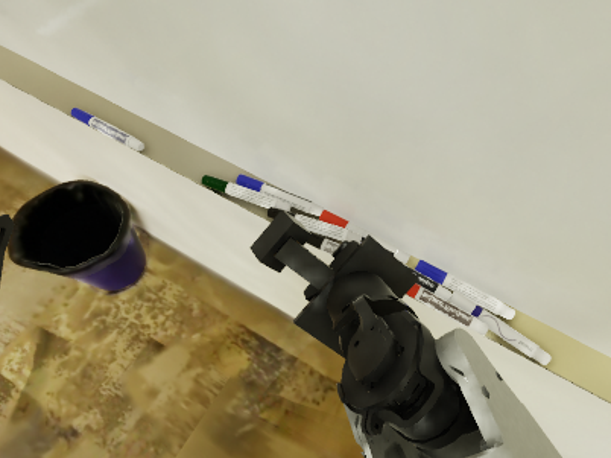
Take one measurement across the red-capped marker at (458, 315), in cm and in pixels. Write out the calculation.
Real span: about 9.7 cm
Opposite edges: (418, 293), (487, 331)
Apparent span = sqrt((487 - 418)^2 + (331 - 293)^2) = 79 px
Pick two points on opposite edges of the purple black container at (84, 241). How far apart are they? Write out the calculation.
Real span: about 30.0 cm
Opposite edges: (68, 278), (95, 182)
Apparent span = sqrt((95 - 68)^2 + (278 - 182)^2) = 100 px
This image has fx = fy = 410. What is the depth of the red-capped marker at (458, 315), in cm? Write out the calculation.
Distance from the camera = focal length * real span / apparent span = 410 * 9.7 / 79 = 50.3 cm
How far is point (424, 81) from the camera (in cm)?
33.5
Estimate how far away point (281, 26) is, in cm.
36.7
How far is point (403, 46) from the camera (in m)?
0.320
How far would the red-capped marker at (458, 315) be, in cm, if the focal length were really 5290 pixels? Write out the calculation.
Distance from the camera = focal length * real span / apparent span = 5290 * 9.7 / 79 = 649.5 cm
